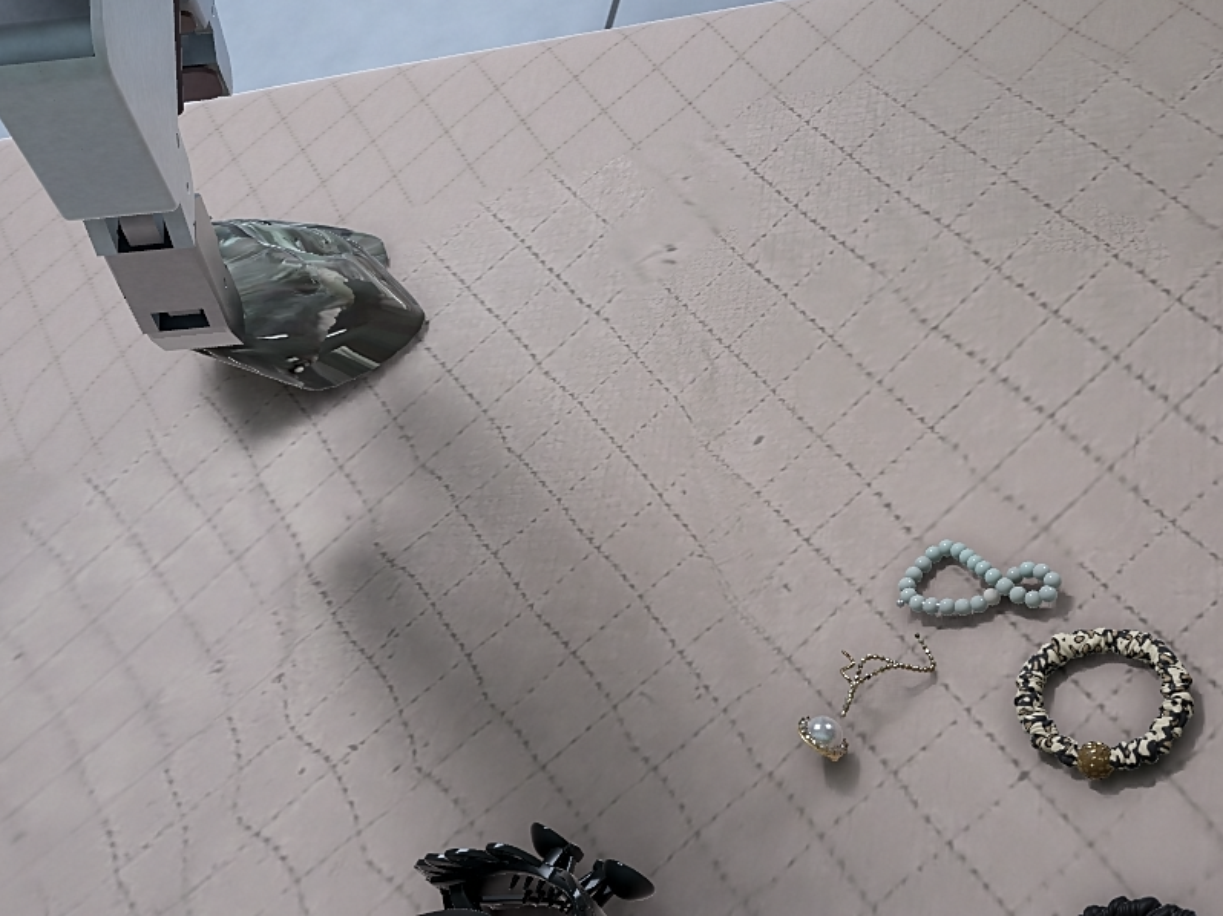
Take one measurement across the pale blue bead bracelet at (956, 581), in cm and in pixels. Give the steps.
True size ≈ 5.3 cm
Edge pixels: (907, 569), (1041, 603)
Apparent size = √((1041 − 907)² + (603 − 569)²) = 138 px
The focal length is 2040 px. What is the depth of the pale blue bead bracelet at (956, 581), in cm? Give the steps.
Distance = focal length × true size ÷ apparent size = 2040 × 5.3 ÷ 138 = 78.3 cm
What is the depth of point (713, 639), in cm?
78.6
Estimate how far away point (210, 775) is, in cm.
84.4
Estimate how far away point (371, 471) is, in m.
0.92
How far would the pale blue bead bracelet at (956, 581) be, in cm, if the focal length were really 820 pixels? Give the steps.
Distance = focal length × true size ÷ apparent size = 820 × 5.3 ÷ 138 = 31.5 cm
